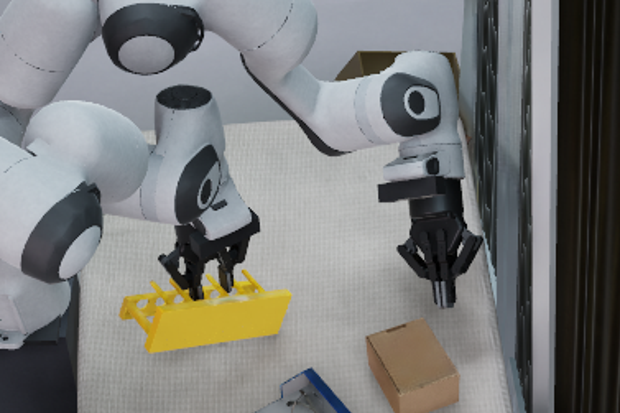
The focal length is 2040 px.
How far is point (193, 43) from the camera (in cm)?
248.6
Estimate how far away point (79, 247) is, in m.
2.13
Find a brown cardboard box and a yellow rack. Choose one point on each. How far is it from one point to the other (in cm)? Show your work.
Brown cardboard box: at (430, 384), depth ≈ 273.2 cm
Yellow rack: at (211, 316), depth ≈ 275.6 cm
Offset in the image plane ≈ 30.9 cm
Depth offset = 275.6 - 273.2 = 2.4 cm
Distance = √(offset in the image plane² + depth offset²) = √(30.9² + 2.4²) = 31.0 cm
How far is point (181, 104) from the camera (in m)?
2.54
